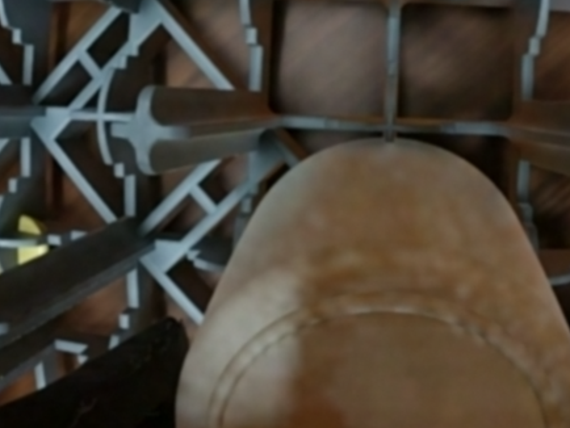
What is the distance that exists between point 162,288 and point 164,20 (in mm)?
86

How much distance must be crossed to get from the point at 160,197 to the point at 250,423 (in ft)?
0.41

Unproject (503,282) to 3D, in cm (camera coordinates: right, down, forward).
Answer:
(2.6, 0.9, 6.9)

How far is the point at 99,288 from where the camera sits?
15.4cm

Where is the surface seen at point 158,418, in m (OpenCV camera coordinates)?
(-0.021, 0.033, 0.094)

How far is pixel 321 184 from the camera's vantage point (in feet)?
0.36

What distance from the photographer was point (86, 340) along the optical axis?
0.19 metres

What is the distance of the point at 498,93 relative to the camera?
16.9 cm

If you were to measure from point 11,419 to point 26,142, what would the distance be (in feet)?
0.43

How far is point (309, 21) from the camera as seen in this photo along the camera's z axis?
175 millimetres

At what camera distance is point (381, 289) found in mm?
70

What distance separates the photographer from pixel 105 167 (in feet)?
0.63

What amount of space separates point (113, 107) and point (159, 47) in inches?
1.33

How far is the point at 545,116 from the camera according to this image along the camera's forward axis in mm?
126

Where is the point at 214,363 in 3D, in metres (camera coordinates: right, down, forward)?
(-0.009, 0.019, 0.075)

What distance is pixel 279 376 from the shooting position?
0.240ft
